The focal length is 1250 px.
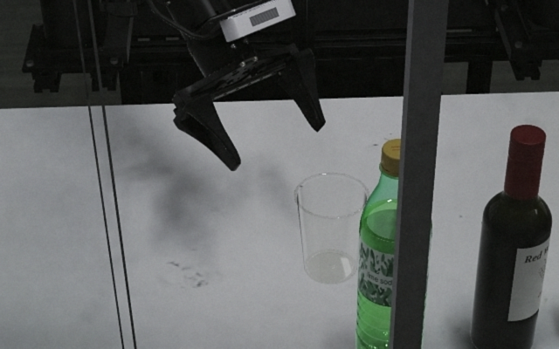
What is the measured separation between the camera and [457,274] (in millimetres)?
1254

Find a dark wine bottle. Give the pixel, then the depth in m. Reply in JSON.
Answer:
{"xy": [508, 260], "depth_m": 1.083}

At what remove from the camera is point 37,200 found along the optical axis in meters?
1.359

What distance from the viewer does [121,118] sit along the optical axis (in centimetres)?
148.8

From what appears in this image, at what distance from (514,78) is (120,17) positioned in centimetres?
155.4

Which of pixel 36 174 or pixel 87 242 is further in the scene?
pixel 36 174

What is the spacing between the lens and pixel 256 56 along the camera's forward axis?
4.022 feet

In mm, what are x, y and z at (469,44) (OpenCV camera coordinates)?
(252, -172, 1655)

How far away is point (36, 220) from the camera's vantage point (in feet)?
4.367

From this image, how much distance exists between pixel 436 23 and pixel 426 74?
0.114 feet

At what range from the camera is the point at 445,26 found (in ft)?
2.387

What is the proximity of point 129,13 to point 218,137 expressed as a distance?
469 mm

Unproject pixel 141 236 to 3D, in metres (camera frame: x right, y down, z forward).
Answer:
(-0.144, 0.065, 1.308)

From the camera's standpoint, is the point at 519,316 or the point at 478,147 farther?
the point at 478,147

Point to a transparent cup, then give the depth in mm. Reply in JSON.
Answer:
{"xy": [332, 224], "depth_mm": 1187}

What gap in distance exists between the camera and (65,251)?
1.288m

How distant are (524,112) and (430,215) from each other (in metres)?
0.713

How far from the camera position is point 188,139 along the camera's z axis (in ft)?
4.760

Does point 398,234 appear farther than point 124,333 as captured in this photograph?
No
